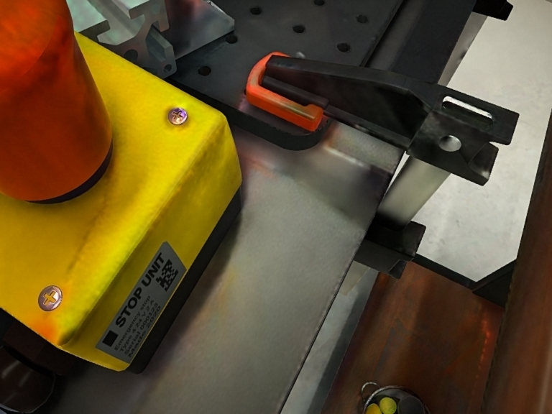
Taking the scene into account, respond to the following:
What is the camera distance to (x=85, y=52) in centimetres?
12.7

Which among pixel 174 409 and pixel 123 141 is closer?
pixel 123 141

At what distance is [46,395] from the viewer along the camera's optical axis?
0.13m

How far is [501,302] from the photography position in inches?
31.94

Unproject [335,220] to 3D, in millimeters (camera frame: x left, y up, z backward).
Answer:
(-25, -6, -174)

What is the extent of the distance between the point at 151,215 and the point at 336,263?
0.08 meters

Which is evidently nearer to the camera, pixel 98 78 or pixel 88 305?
pixel 88 305

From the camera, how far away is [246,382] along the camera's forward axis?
0.14m

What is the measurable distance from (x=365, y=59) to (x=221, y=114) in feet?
0.38

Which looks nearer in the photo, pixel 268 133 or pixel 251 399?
pixel 251 399

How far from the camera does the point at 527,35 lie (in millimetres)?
1341

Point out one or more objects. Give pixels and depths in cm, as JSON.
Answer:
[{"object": "metal pot", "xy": [398, 394], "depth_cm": 72.6}, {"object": "bar clamp", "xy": [463, 135], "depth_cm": 14.9}]

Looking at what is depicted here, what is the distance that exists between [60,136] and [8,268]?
0.126 ft

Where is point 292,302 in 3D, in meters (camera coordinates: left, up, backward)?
(-0.006, -0.037, -0.156)

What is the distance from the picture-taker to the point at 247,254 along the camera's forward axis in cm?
16.4

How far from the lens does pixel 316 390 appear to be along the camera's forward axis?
0.80 metres

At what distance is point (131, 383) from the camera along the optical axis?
0.456ft

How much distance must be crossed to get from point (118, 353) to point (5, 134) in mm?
65
